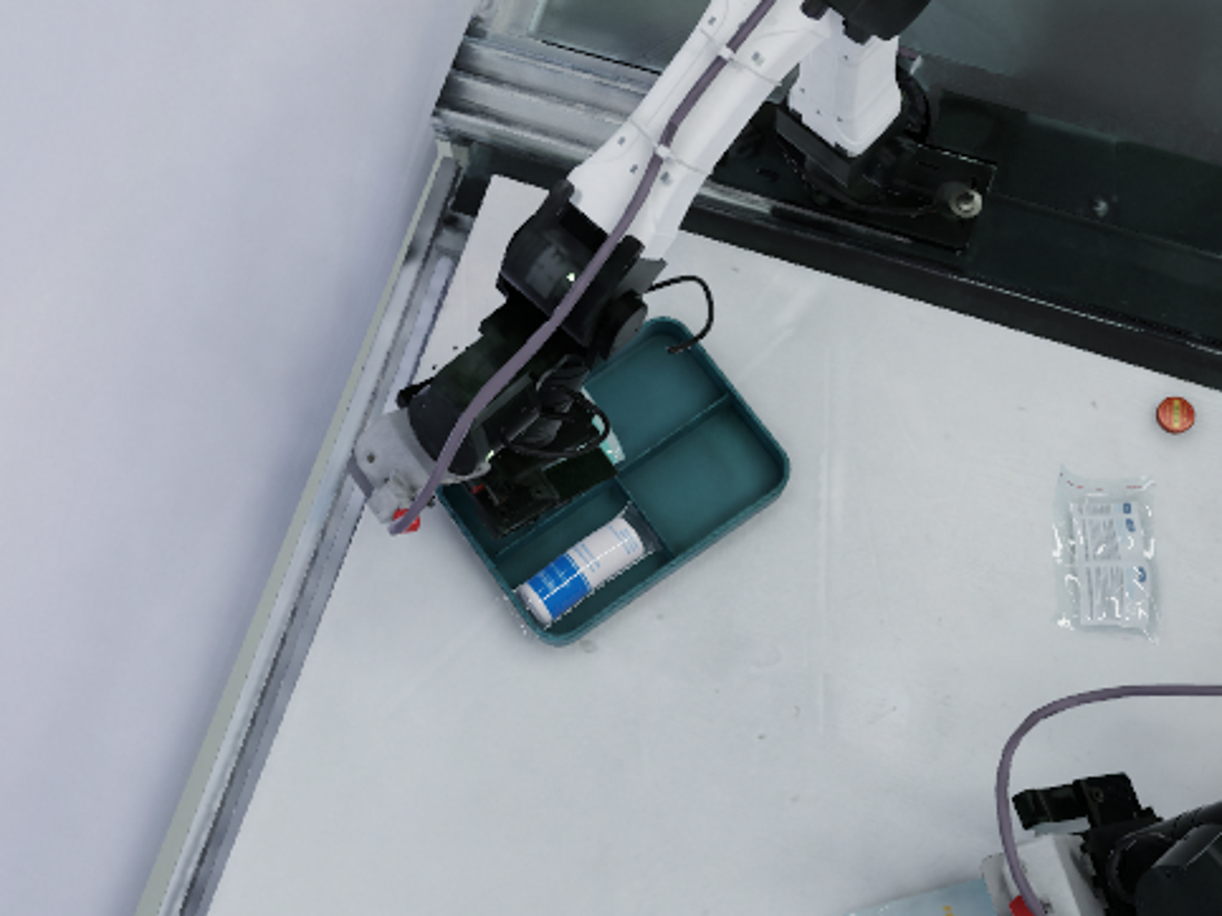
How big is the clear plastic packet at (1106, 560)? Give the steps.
Physical size ~ 10.9 cm
Edge pixels: (1105, 632), (1108, 478)
Size in pixels = sqrt((1108 - 1105)**2 + (632 - 478)**2) = 154 px
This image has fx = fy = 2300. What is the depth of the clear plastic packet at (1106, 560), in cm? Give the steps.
Depth = focal length * physical size / size in pixels = 2300 * 10.9 / 154 = 162.8 cm
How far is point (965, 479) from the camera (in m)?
1.608
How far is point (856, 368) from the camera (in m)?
1.645
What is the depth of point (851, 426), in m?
1.628
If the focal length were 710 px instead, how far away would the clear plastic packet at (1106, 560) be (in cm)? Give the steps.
Depth = focal length * physical size / size in pixels = 710 * 10.9 / 154 = 50.3 cm
